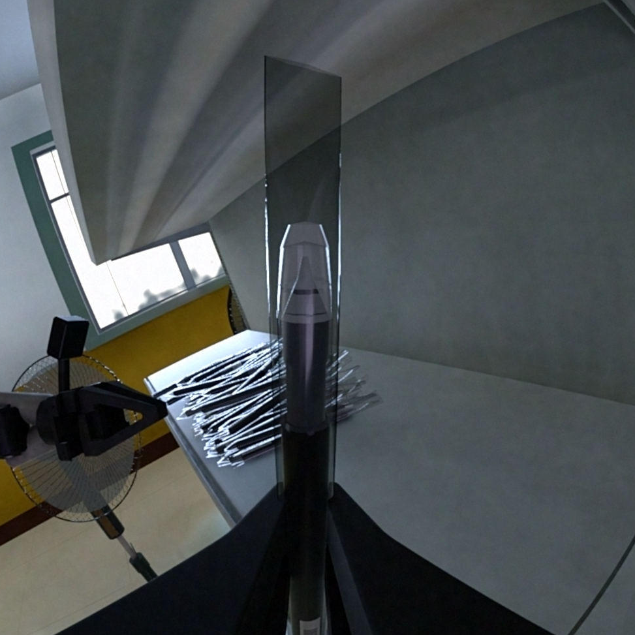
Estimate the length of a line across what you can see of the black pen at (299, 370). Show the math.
Actual size ≈ 1.1 cm
Edge pixels: (270, 370), (338, 370)
Apparent size = 338 - 270 = 68 px
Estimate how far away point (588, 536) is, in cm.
16.9
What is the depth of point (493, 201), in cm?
28.1
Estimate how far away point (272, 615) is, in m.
0.070
